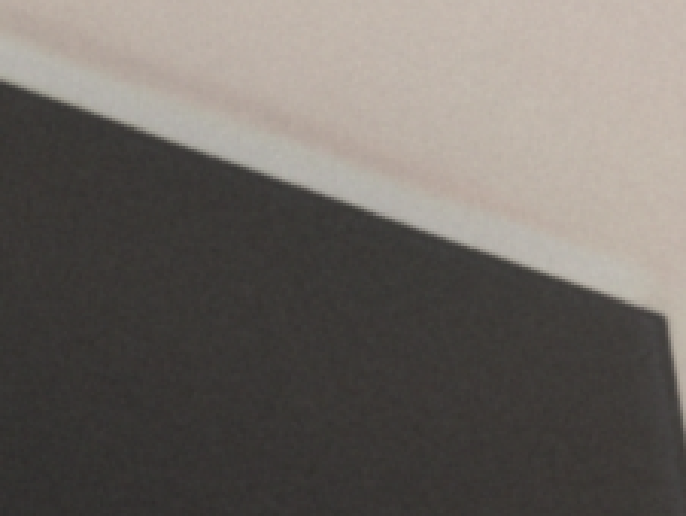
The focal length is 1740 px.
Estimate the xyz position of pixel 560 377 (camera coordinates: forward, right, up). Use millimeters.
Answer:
(362, 44, -25)

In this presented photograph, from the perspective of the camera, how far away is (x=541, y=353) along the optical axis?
1.199 feet

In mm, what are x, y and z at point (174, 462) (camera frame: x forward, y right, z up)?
(299, -29, -35)

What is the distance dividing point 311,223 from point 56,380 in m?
0.083

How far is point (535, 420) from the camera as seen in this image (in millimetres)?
349

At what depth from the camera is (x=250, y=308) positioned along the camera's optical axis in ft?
1.107

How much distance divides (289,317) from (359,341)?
0.015 m

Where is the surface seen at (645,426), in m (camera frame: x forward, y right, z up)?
(0.362, 0.061, -0.035)

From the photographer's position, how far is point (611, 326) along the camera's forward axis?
38.3cm

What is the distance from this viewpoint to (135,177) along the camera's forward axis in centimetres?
35.2

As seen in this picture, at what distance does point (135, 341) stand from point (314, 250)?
0.056 meters

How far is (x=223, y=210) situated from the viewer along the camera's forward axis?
1.169 ft

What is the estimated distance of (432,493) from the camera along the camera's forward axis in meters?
0.321

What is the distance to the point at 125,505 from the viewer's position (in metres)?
0.287

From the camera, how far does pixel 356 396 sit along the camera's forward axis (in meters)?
0.332
